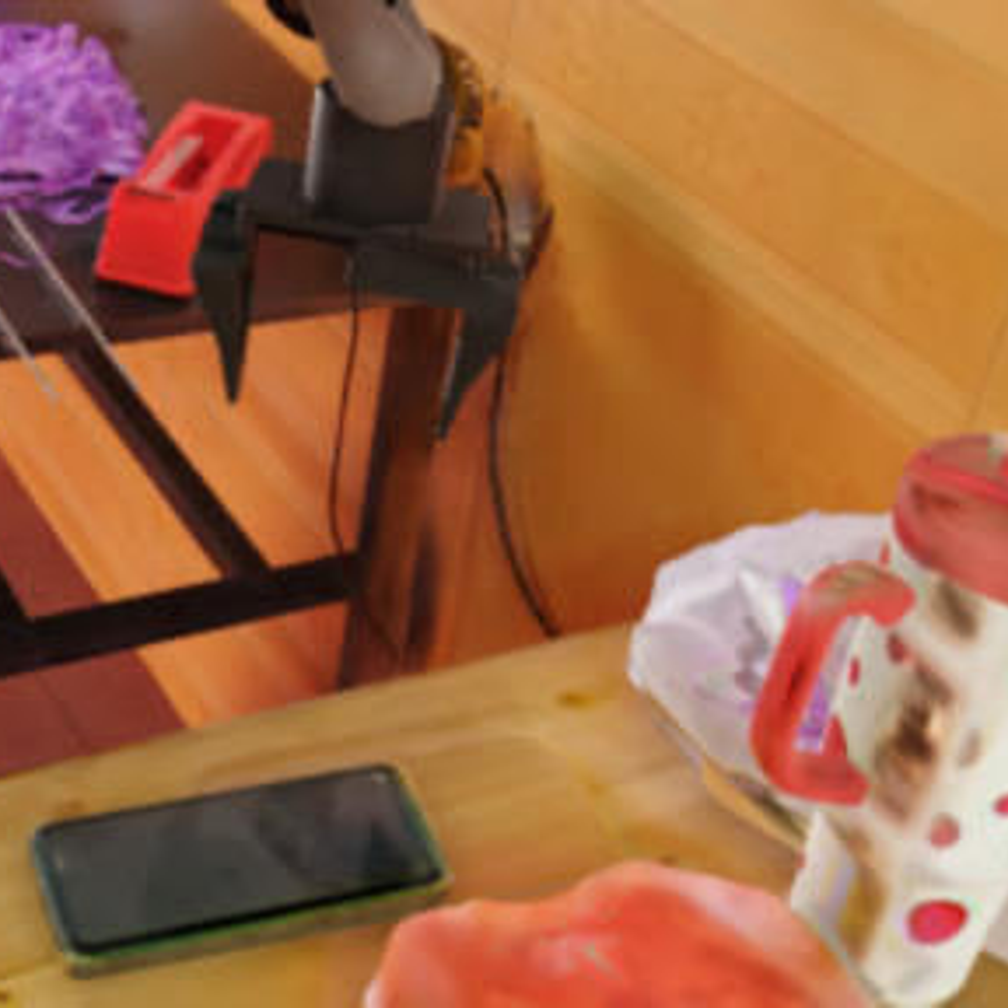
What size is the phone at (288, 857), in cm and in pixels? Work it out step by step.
True size ≈ 17.0 cm
Endpoints: (38, 906), (433, 830)
Size in pixels = √((433 − 38)² + (906 − 830)²) = 402 px
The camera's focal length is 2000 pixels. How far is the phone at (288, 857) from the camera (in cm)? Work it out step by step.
Depth = focal length × true size / size in pixels = 2000 × 17.0 / 402 = 84.6 cm
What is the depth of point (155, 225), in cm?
118.0
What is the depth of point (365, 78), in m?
0.774
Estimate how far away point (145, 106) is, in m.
1.381
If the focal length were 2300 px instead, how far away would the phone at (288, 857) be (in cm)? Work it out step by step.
Depth = focal length × true size / size in pixels = 2300 × 17.0 / 402 = 97.3 cm
